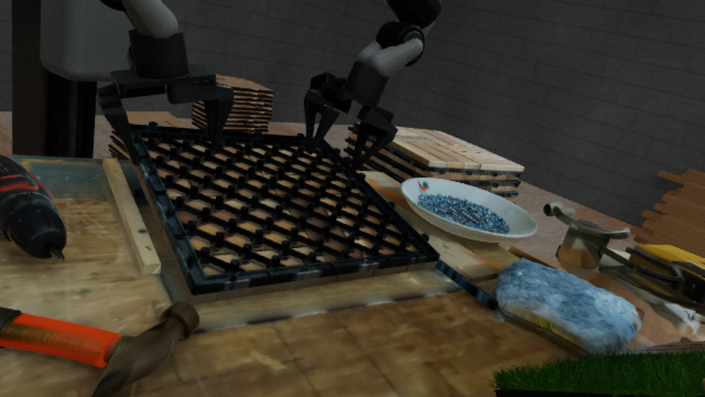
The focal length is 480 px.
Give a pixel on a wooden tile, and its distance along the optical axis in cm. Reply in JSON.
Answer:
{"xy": [427, 146], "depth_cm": 108.5}

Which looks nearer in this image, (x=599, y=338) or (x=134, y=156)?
(x=599, y=338)

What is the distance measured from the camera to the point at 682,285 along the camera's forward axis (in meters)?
1.267

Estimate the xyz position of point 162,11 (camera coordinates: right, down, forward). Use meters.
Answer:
(-0.192, -0.189, 0.481)

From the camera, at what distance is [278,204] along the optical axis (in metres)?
0.594

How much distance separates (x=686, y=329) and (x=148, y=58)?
139.1cm

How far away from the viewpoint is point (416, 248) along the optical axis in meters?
0.615

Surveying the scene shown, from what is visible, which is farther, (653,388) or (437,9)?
(437,9)

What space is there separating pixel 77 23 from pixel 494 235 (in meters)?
0.698

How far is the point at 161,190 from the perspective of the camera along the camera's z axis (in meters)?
0.531

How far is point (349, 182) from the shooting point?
0.703m

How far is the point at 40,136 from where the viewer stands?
870 millimetres

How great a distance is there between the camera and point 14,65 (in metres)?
0.867

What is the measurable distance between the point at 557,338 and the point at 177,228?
0.415 metres

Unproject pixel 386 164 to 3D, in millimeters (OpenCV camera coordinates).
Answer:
(75, -75, 1063)

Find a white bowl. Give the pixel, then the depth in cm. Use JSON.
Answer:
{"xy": [414, 185], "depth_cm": 82.5}

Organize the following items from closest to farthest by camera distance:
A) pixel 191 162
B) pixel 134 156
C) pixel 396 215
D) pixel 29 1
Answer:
pixel 134 156
pixel 191 162
pixel 396 215
pixel 29 1

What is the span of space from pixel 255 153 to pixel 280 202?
122 millimetres

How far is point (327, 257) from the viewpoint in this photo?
533mm
